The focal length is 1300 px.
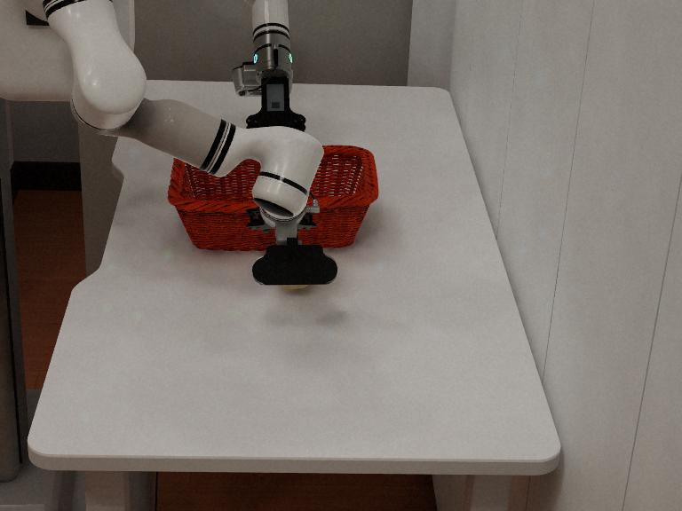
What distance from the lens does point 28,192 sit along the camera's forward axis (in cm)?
366.9

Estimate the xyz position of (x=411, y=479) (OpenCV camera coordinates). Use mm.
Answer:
(140, 444, 2563)

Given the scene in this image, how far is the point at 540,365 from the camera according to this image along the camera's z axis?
5.102 ft

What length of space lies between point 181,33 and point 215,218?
800 mm

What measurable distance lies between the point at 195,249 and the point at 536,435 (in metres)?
0.590

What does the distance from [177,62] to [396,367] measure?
1.121 metres

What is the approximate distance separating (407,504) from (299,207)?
1232 millimetres

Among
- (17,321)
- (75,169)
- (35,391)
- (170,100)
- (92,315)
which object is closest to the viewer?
(170,100)

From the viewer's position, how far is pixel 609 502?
4.026ft

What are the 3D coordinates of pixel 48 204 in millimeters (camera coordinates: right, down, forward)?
(-814, -142, 3602)

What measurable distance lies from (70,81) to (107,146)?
36.81 inches

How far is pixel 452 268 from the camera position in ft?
5.836

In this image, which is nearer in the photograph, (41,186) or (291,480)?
(291,480)

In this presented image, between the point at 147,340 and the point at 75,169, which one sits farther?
the point at 75,169

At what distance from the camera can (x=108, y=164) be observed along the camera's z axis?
2567mm

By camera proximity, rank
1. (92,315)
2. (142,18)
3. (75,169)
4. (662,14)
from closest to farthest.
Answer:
(662,14) → (92,315) → (142,18) → (75,169)

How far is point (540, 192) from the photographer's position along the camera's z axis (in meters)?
1.574

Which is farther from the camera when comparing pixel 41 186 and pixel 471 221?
pixel 41 186

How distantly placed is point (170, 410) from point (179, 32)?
3.830 feet

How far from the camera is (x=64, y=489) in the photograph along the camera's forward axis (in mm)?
1955

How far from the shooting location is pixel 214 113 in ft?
7.390

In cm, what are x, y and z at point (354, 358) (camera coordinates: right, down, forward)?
(1.7, 12.5, 156.1)

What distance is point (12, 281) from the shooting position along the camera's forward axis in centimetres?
186.3
